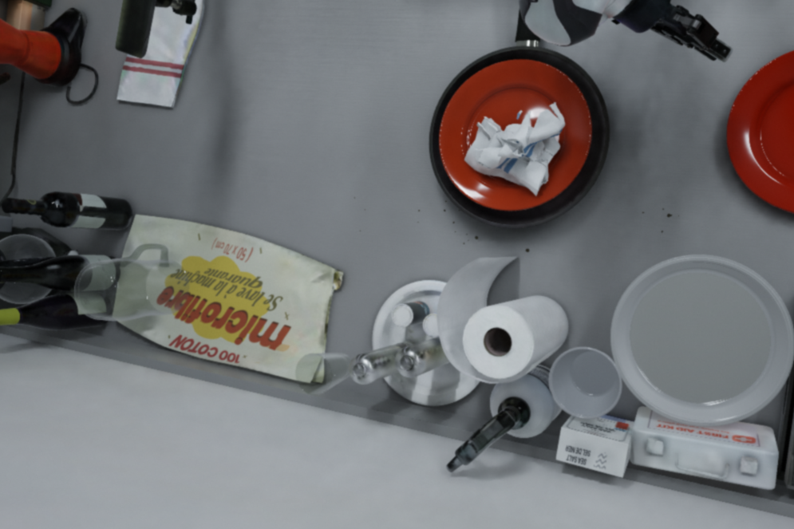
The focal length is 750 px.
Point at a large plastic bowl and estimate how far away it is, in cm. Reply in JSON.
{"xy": [730, 368], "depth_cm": 119.6}
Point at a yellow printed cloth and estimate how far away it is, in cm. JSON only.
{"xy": [228, 323], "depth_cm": 157.0}
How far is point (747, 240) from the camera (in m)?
1.206
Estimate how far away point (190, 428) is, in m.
1.171
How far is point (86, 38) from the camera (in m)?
1.732
